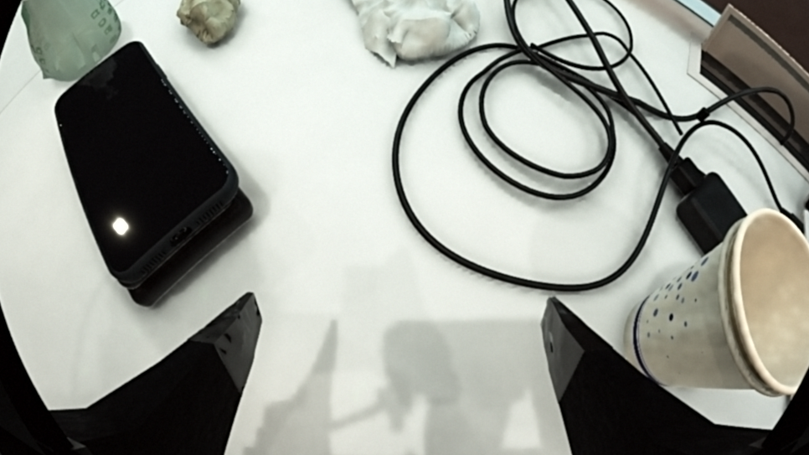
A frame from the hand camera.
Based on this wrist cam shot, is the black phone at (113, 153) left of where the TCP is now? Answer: yes
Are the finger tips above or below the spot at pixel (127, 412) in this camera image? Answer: above
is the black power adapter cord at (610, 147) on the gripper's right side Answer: yes
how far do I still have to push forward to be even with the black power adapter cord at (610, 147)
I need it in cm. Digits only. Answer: 12.7
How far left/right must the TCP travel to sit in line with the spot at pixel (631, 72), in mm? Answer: right by 190
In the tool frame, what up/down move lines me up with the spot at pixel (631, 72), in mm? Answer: up by 44
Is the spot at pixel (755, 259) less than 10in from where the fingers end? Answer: yes
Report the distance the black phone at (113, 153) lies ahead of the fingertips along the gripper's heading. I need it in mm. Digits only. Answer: 74
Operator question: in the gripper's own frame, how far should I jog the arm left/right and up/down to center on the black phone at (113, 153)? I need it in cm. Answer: left by 15.8 and up by 2.7
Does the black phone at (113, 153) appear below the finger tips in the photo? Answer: no
